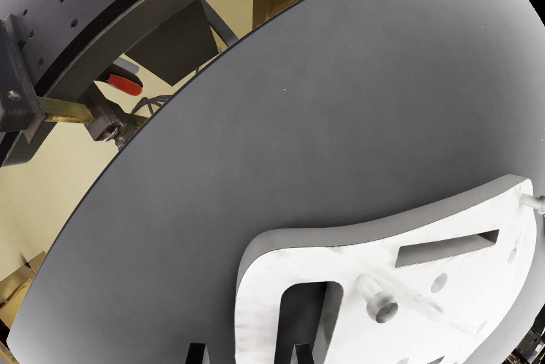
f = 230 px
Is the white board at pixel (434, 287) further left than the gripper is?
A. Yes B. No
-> B
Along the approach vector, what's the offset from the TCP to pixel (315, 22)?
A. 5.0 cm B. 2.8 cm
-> B
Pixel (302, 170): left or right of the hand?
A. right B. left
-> A
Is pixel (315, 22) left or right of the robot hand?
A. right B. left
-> A
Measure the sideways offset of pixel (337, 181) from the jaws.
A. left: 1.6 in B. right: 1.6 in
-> B
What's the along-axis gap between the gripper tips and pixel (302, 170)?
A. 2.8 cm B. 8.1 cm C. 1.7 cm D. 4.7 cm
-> A
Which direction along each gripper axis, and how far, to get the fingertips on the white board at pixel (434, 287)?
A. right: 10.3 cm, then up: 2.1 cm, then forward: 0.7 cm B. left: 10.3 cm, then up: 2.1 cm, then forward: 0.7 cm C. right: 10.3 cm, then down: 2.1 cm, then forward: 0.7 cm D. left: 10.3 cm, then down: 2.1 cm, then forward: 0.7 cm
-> A
